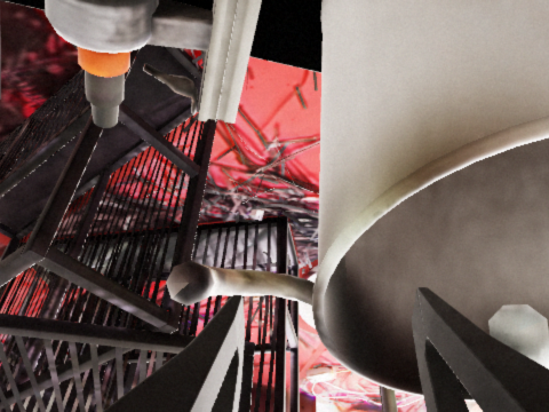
Operator: Can you estimate how far the scattered black strips at 305,224 is from the spot at 448,132? Reply in plain English.
Robot: Roughly 1.051 m.
Operator: Compute the depth of the scattered black strips at 305,224 in camera coordinates. Reply in plain English.
Robot: It's roughly 1.157 m from the lens.
Operator: Can you see whether the spot at 112,295 or the spot at 206,28 is farther from the camera? Reply in plain English.
Robot: The spot at 112,295 sits farther back.
Operator: Depth order question: does the spot at 370,44 come after the spot at 494,33 going away from the camera? Reply YES or NO.
Robot: YES
Operator: Which would the camera see as farther away: the spot at 10,72 or the spot at 394,411? Reply in plain English.
Robot: That would be the spot at 394,411.
